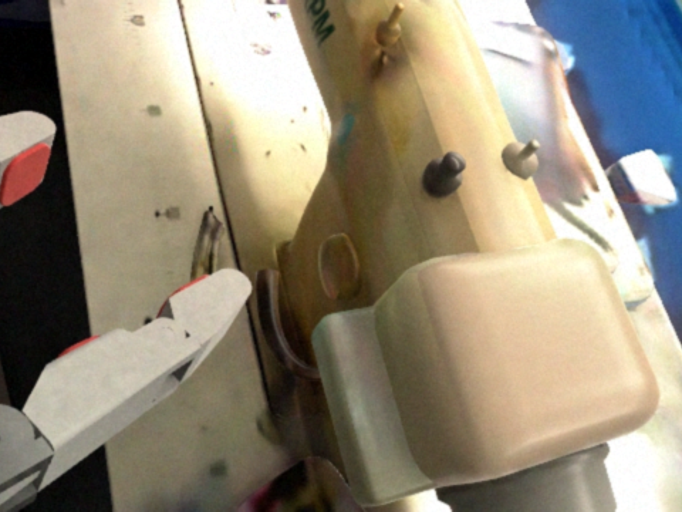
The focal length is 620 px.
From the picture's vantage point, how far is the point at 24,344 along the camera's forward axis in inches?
44.66

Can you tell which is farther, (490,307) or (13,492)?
(490,307)

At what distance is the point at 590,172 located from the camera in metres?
0.630

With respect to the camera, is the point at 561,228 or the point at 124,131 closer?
the point at 124,131

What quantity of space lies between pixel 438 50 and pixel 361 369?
0.188m

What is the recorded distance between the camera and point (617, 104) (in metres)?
0.983

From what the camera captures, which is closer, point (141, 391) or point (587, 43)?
point (141, 391)

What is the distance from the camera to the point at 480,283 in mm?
291

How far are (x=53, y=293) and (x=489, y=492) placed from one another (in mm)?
1084

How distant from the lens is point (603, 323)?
302 millimetres

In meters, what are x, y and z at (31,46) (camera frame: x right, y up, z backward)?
(-0.684, 0.464, -1.385)

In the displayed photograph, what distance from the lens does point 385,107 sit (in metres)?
0.344

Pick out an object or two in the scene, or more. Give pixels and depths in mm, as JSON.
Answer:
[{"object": "folded olive strip", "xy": [210, 225], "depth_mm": 515}]

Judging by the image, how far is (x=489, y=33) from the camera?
672mm

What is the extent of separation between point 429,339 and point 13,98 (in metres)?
1.325

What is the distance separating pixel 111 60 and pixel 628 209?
29.94 inches

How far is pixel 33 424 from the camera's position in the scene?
0.210 metres

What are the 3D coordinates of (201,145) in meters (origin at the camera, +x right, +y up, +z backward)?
(-0.124, 0.097, -0.548)
